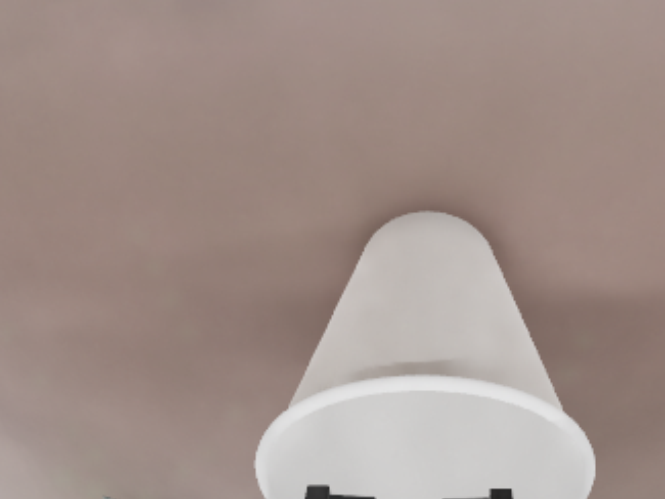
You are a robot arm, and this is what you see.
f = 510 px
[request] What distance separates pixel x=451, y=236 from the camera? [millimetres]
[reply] 165 mm.
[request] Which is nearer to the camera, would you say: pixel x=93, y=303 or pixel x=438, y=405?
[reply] Pixel x=438, y=405.
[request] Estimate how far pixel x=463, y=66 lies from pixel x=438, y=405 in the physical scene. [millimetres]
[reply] 120 mm.
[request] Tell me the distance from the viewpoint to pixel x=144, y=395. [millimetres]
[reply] 271 mm.
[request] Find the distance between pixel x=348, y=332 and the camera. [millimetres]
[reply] 123 mm.
